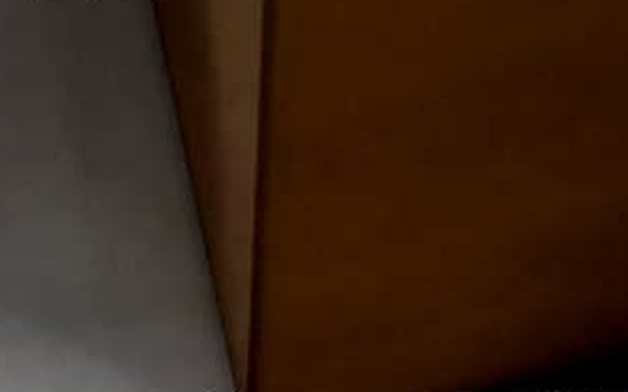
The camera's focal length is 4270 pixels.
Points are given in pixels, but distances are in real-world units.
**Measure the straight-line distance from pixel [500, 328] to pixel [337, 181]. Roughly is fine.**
Roughly 19 cm

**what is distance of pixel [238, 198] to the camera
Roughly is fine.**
Roughly 228 cm

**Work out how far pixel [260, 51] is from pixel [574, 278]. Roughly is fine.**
Roughly 30 cm

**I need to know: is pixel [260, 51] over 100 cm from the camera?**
Yes

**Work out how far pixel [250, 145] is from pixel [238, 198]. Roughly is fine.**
Roughly 8 cm

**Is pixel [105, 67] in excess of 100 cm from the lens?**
Yes

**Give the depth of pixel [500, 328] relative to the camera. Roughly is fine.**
Roughly 236 cm

